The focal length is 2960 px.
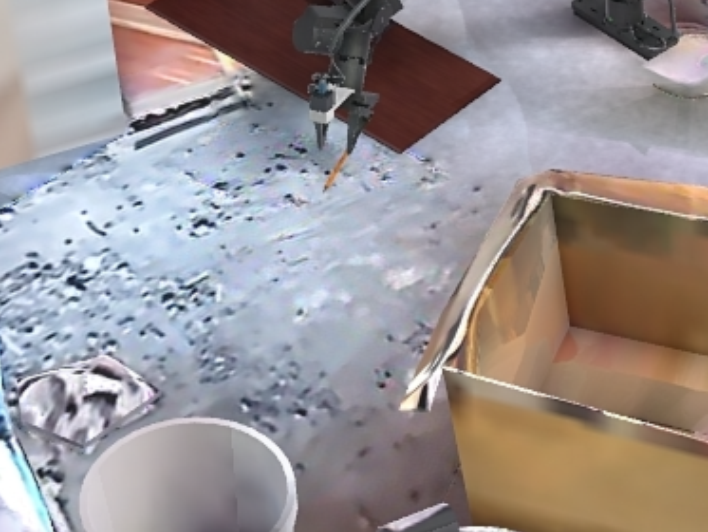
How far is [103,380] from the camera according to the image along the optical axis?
440.4cm

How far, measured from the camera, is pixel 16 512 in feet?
13.79

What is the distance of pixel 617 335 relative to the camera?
4423mm

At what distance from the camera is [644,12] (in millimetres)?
4996

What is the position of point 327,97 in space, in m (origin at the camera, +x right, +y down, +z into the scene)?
(-0.041, -0.262, 4.624)

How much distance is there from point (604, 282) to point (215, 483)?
73.3cm

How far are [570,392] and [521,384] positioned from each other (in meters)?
0.10

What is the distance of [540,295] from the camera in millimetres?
4309

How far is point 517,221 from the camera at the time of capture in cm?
428.0

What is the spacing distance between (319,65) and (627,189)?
81.3cm

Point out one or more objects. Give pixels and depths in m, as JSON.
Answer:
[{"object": "mottled grey-white scrap", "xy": [88, 394], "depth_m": 4.390}, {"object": "white bucket", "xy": [211, 512], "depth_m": 4.011}]

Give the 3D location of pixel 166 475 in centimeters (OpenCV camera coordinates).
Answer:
(-25.1, 28.0, 396.2)

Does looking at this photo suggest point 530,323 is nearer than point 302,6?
Yes

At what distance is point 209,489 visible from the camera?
3.98m

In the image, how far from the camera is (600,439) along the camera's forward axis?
12.886 ft

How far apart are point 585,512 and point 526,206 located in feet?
1.65
